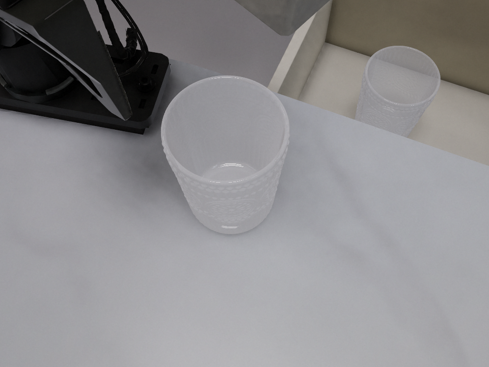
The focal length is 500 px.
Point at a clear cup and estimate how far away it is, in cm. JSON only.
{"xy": [417, 83], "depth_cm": 56.0}
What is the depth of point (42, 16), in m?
0.171
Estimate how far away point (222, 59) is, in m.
0.926
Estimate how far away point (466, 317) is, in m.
0.358
